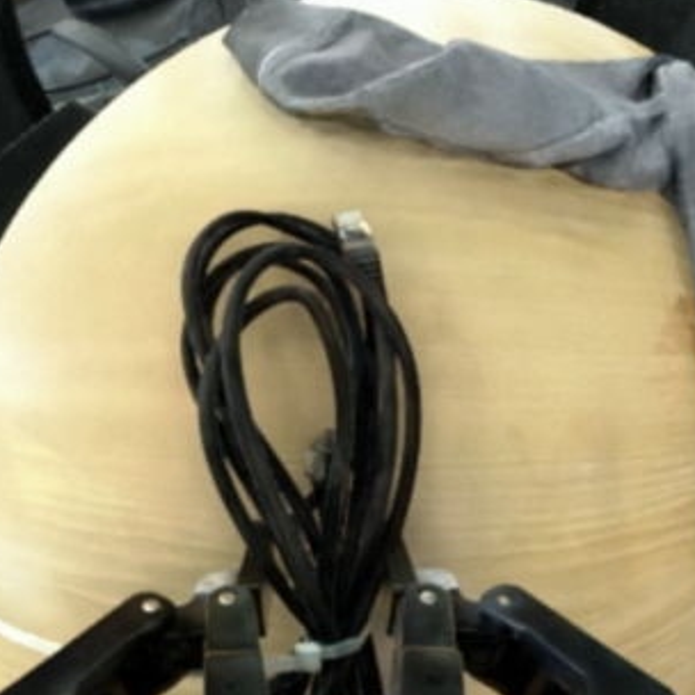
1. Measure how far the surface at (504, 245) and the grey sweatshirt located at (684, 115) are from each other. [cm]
Approx. 19.2 cm.
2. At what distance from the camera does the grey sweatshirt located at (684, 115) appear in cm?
Approx. 18.4 cm.
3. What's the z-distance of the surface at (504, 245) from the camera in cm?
Approx. 19.0 cm.
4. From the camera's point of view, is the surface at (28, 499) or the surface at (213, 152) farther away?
The surface at (213, 152).
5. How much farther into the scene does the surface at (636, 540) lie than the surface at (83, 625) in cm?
Approx. 3.0 cm.
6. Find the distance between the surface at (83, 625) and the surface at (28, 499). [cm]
Approx. 6.2 cm.
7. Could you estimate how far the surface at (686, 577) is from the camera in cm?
Approx. 14.8 cm.
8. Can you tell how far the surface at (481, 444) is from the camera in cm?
Approx. 16.1 cm.
